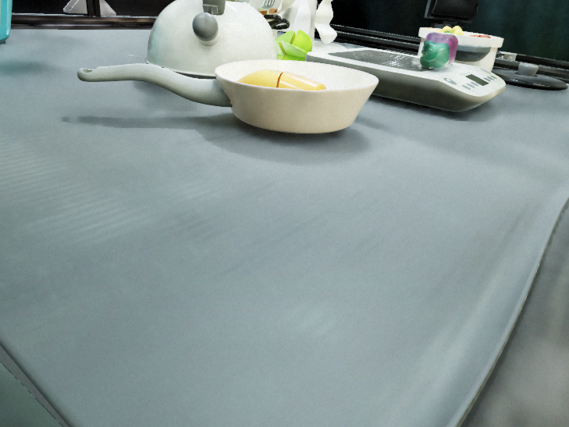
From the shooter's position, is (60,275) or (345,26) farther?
(345,26)

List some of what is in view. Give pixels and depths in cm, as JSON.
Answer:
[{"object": "black round lid", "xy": [527, 80], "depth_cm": 61.5}, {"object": "purple eggplant", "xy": [440, 52], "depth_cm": 42.5}, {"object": "white kitchen utensil", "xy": [322, 29], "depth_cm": 70.0}, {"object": "toy frying pan", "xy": [340, 85], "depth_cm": 36.6}]

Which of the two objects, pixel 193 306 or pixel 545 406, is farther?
pixel 193 306

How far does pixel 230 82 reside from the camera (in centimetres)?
29.2

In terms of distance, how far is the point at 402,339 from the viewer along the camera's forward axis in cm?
13.6

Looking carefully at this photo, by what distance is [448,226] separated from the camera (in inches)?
8.18

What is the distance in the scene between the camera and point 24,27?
2.192ft

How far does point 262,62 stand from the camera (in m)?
0.373

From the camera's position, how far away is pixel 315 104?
283mm

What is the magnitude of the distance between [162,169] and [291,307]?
0.419ft

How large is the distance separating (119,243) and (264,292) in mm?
61

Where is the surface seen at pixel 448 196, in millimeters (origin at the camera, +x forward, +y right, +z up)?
(241, 89, 9)

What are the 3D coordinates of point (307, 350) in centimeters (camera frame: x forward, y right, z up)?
(13.0, 0.7, -3.9)

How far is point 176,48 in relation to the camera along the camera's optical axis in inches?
15.40

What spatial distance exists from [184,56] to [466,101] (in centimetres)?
24.6

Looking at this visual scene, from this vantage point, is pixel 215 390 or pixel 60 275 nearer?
pixel 215 390

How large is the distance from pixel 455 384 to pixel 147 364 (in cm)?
8.2

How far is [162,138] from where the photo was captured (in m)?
0.288
